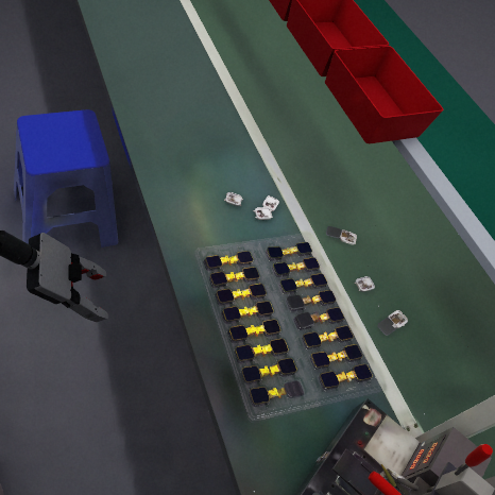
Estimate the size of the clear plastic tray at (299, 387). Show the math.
Real size ≈ 44.0 cm
Opposite edges: (262, 239), (317, 406)
Size in the image = √((317 − 262)² + (406 − 239)²) = 176 px
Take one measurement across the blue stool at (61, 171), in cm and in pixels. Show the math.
Real size ≈ 43.1 cm
Opposite edges: (55, 112), (67, 225)
Size in the image = √((67 − 55)² + (225 − 112)²) = 114 px
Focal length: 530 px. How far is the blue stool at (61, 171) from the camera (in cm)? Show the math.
Depth = focal length × real size / size in the image = 530 × 43.1 / 114 = 200.4 cm
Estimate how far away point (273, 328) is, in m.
1.271
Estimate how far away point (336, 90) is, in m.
1.097
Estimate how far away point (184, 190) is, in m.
1.511
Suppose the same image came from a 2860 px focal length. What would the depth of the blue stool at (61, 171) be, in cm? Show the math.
Depth = focal length × real size / size in the image = 2860 × 43.1 / 114 = 1081.3 cm
